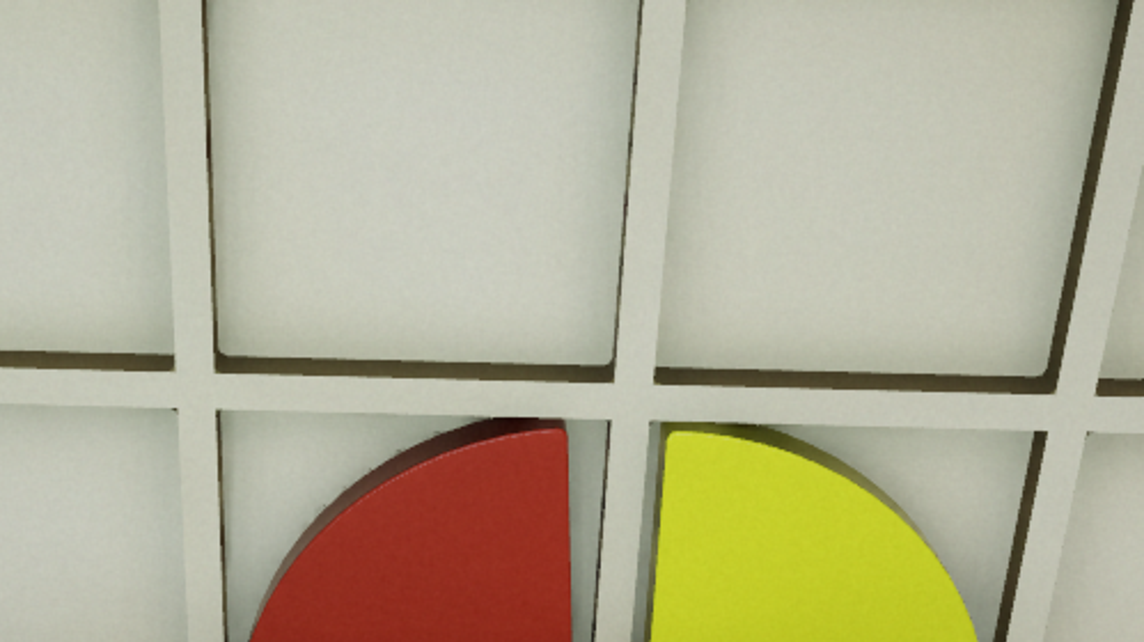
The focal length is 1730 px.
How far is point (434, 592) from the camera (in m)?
0.121
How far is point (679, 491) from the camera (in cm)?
11.7
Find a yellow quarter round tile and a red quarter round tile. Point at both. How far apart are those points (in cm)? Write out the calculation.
Yellow quarter round tile: pixel (787, 533), depth: about 11.8 cm
Red quarter round tile: pixel (406, 588), depth: about 12.1 cm
Gap in the image plane: about 2.6 cm
Depth gap = 12.1 - 11.8 = 0.3 cm
Total distance = sqrt(gap in the image plane^2 + depth gap^2) = sqrt(2.6^2 + 0.3^2) = 2.6 cm
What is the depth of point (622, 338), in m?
0.114
